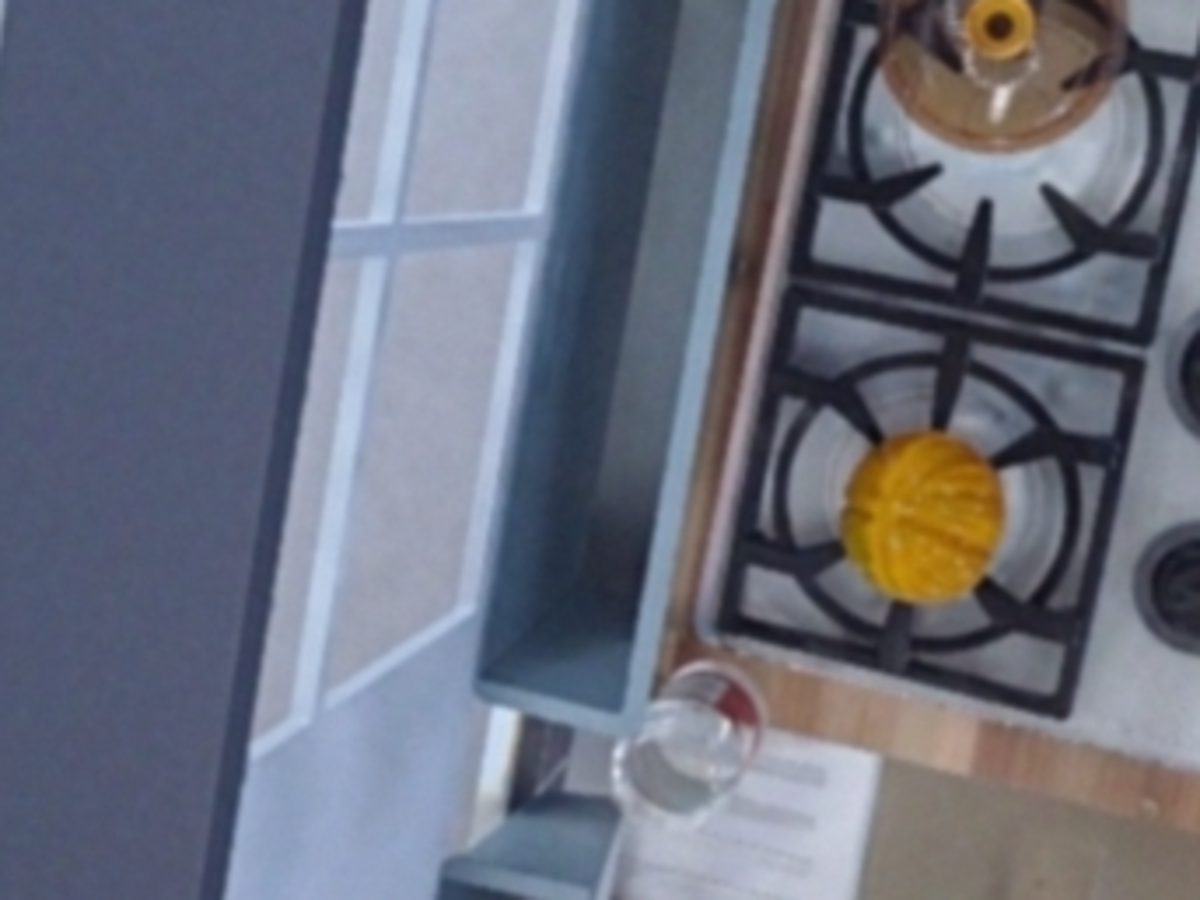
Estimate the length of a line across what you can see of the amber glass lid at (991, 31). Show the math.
Physical span ≈ 8.8 cm
Edge pixels: (875, 31), (1129, 31)
Span in pixels = 1129 - 875 = 254 px
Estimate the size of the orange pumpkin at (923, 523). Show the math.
Physical span ≈ 6.0 cm
Edge pixels: (923, 431), (923, 601)
Span in pixels = 601 - 431 = 170 px
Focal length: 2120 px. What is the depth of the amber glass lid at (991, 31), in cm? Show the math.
Distance from the camera = focal length * physical span / span in pixels = 2120 * 8.8 / 254 = 73.4 cm
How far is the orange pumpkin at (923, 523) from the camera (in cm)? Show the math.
Distance from the camera = focal length * physical span / span in pixels = 2120 * 6.0 / 170 = 74.8 cm
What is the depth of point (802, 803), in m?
0.83
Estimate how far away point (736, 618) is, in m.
0.81
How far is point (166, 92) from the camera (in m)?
0.32
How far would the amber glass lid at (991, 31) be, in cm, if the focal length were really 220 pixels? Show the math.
Distance from the camera = focal length * physical span / span in pixels = 220 * 8.8 / 254 = 7.6 cm
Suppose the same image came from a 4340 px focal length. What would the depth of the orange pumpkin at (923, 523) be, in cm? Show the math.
Distance from the camera = focal length * physical span / span in pixels = 4340 * 6.0 / 170 = 153.2 cm
